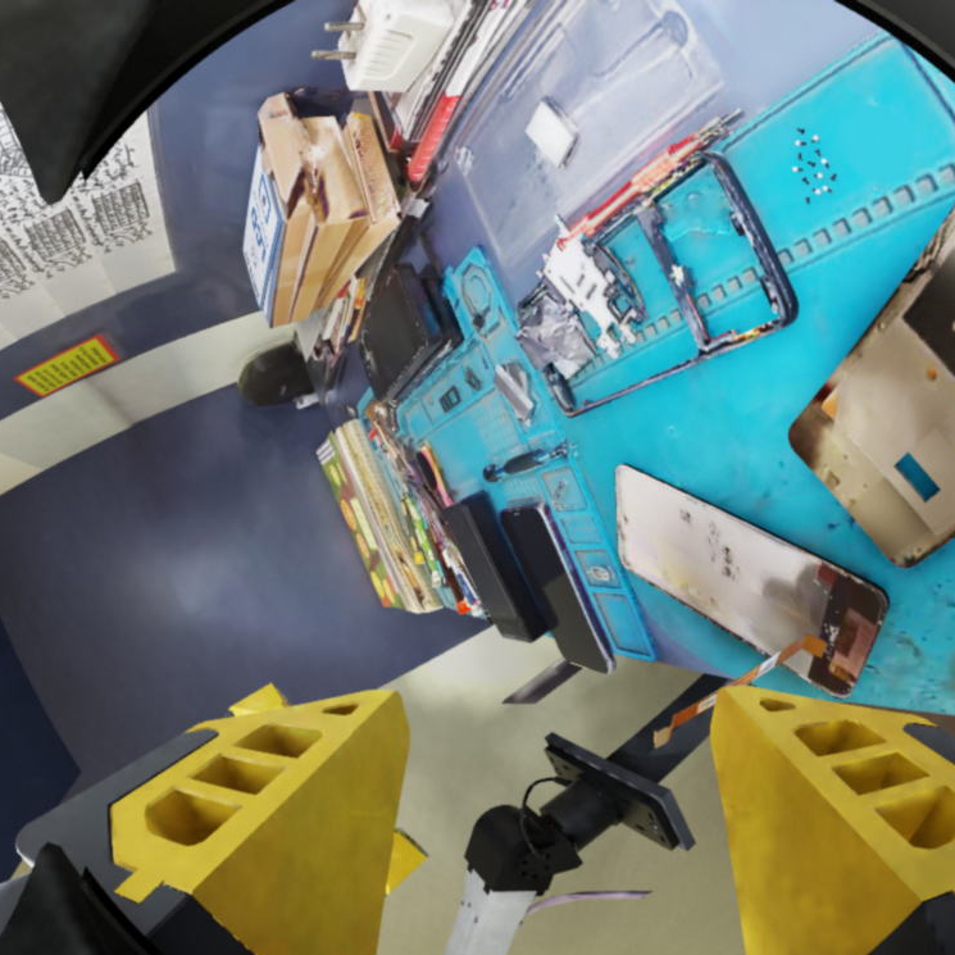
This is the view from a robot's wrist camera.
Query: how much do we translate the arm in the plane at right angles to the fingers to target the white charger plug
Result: Shift 9.4 centimetres left and 20.7 centimetres up.
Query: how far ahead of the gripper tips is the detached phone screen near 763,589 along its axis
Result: I'd say 13.0 centimetres.
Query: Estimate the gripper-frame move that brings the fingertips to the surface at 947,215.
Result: The move is 10.9 centimetres right, 10.4 centimetres up and 5.8 centimetres forward.
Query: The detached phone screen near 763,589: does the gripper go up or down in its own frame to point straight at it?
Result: To aim directly at the detached phone screen near 763,589, the end effector must shift, in its own frame, down.
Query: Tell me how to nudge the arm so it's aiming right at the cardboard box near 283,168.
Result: Move 16.1 centimetres left and 15.7 centimetres up to align with the cardboard box near 283,168.
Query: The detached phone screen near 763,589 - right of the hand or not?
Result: yes
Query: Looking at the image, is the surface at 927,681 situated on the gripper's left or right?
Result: right
